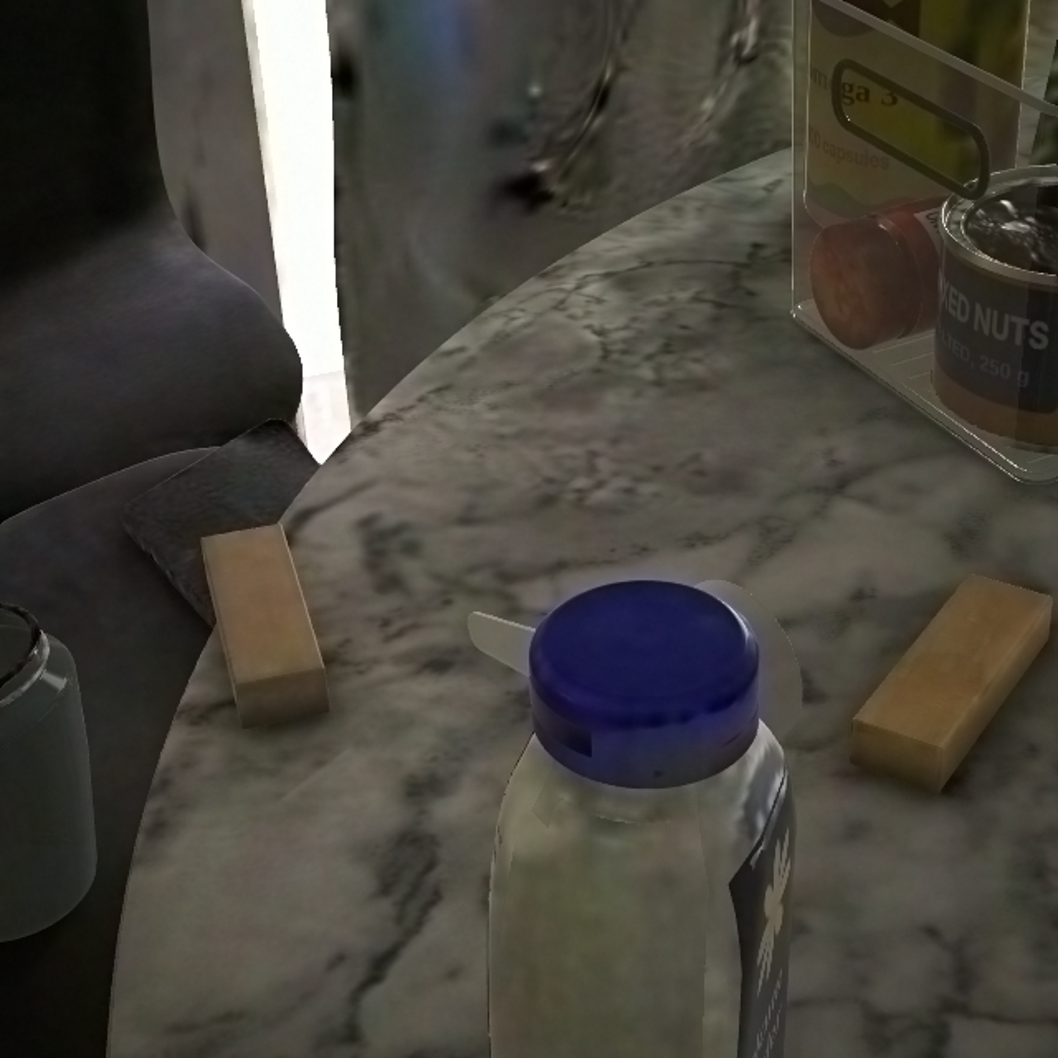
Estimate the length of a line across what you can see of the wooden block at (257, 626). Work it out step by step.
Actual span ≈ 2.5 cm
Edge pixels: (220, 635), (308, 615)
Span in pixels = √((308 − 220)² + (635 − 615)²) = 90 px
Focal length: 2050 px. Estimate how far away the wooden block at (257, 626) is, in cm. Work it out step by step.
Distance = focal length × actual span / span in pixels = 2050 × 2.5 / 90 = 56.9 cm
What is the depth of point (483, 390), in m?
0.703
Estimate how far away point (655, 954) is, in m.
0.347
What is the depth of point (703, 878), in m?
0.346
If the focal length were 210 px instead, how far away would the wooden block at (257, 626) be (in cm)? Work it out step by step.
Distance = focal length × actual span / span in pixels = 210 × 2.5 / 90 = 5.8 cm
